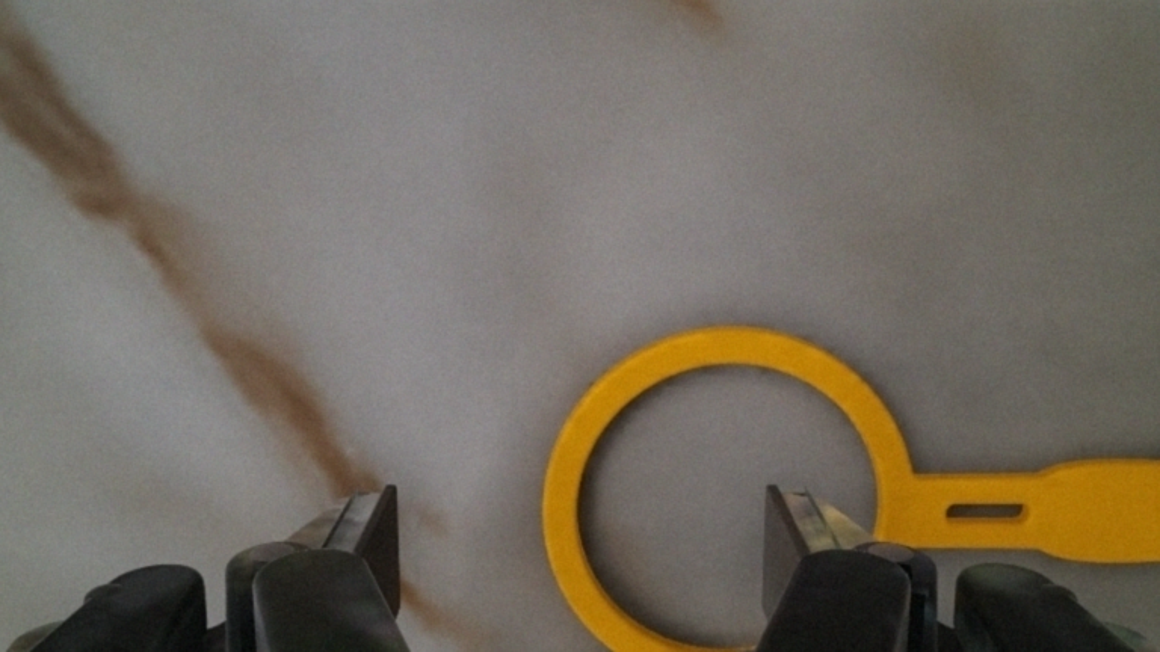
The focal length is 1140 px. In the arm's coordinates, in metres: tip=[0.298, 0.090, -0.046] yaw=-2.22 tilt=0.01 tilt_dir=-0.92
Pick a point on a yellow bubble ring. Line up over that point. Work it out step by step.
Yellow bubble ring: pixel (1110, 501)
Spot straight below the gripper: (580, 499)
Error right in the picture ≈ 0.087 m
Error up in the picture ≈ 0.002 m
Picture right, in the arm's axes = (cos(yaw), sin(yaw)) = (cos(-2.22), sin(-2.22)) = (-0.605, -0.797)
Picture up, in the arm's axes = (-sin(yaw), cos(yaw)) = (0.797, -0.605)
Move = error right · picture right + error up · picture up = 0.087 · (-0.605, -0.797) + 0.002 · (0.797, -0.605) = (-0.051, -0.071) m
Goal = tip + move = (0.298, 0.090) + (-0.051, -0.071) = (0.247, 0.019) m
Length of the move = √((-0.051)² + (-0.071)²) = 0.087 m
Already lined up (within 0.02 m)? 0.087 ≥ 0.02, so no
